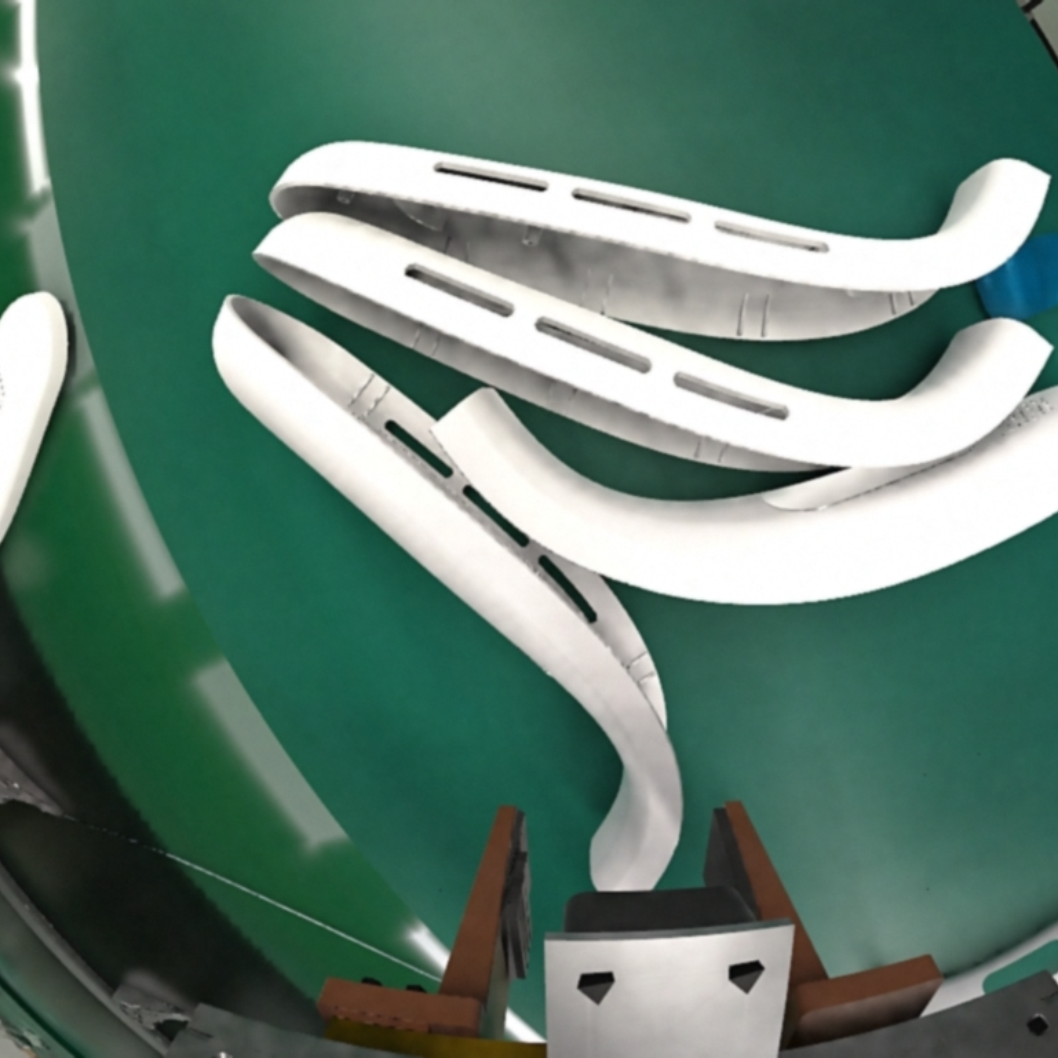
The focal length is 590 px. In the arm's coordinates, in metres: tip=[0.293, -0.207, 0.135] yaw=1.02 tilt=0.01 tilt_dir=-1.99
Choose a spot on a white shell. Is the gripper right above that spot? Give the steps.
White shell: at (697, 291)
Going straight down, the gripper lands at: (613, 740)
Offset right in the picture: about 0.020 m
Offset up in the picture: about 0.139 m
Picture right, in the arm's axes = (cos(yaw), sin(yaw)) = (cos(1.02), sin(1.02)) = (0.523, 0.852)
Picture up, in the arm's axes = (-sin(yaw), cos(yaw)) = (-0.852, 0.523)
Move = offset right * picture right + offset up * picture up = 0.020 * (0.523, 0.852) + 0.139 * (-0.852, 0.523) = (-0.108, 0.090) m
Target = tip + move = (0.293, -0.207) + (-0.108, 0.090) = (0.185, -0.117) m
Distance to move = sqrt((-0.108)^2 + 0.090^2) = 0.141 m
Lined up (within 0.02 m)? 0.141 >= 0.02, so no
